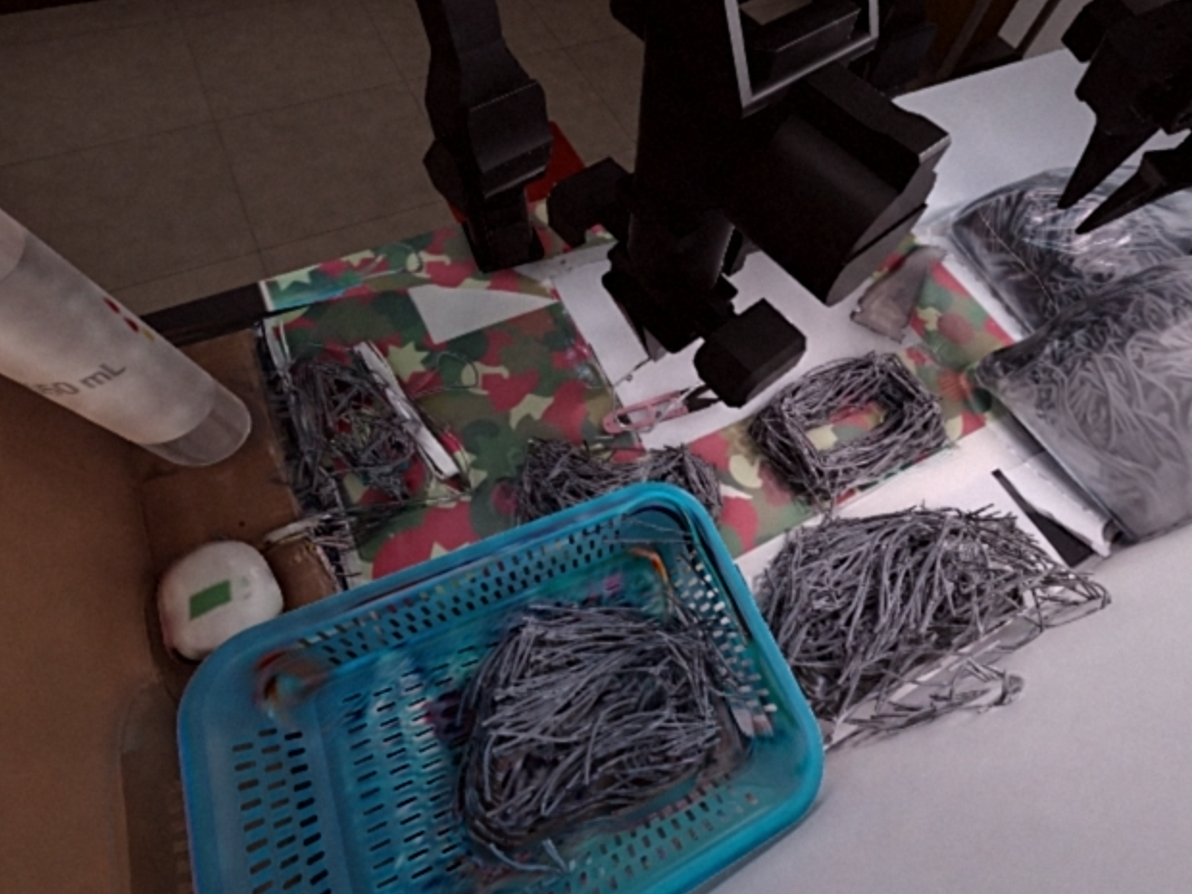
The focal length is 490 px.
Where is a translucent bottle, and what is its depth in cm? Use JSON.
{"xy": [66, 347], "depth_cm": 25.0}
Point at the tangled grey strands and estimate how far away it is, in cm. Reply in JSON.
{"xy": [320, 366], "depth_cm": 40.7}
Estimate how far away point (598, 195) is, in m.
0.309
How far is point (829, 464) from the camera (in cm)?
38.4
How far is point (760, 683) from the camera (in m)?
0.300
